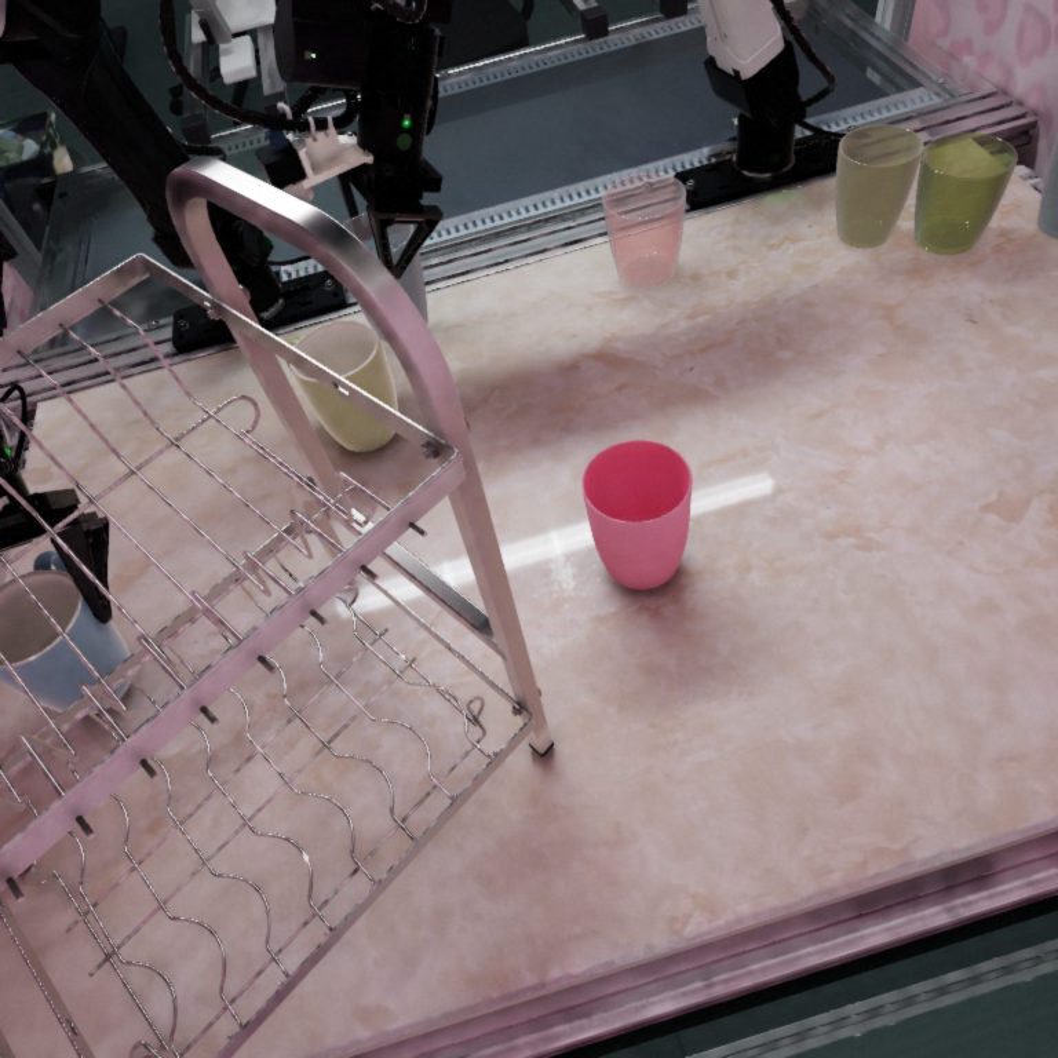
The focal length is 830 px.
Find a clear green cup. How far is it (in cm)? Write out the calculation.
Position in the image: (864, 199)
Endpoints: (836, 176), (908, 194)
Span in pixels = √((908 - 836)² + (194 - 176)²) = 74 px
Physical span ≈ 7.2 cm
Distance = focal length · physical span / span in pixels = 830 · 7.2 / 74 = 80.8 cm
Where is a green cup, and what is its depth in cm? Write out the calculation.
Position in the image: (949, 168)
Endpoints: (918, 175), (997, 208)
Span in pixels = √((997 - 918)² + (208 - 175)²) = 86 px
Physical span ≈ 8.0 cm
Distance = focal length · physical span / span in pixels = 830 · 8.0 / 86 = 77.2 cm
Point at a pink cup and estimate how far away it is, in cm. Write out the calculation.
Position in the image: (641, 553)
Endpoints: (637, 439), (637, 589)
Span in pixels = 589 - 439 = 150 px
Physical span ≈ 11.6 cm
Distance = focal length · physical span / span in pixels = 830 · 11.6 / 150 = 64.2 cm
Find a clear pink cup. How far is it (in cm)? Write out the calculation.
Position in the image: (652, 208)
Endpoints: (644, 173), (644, 288)
Span in pixels = 288 - 173 = 115 px
Physical span ≈ 11.4 cm
Distance = focal length · physical span / span in pixels = 830 · 11.4 / 115 = 82.3 cm
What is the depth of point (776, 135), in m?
0.917
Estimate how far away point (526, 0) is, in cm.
210.8
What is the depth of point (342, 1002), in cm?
51.3
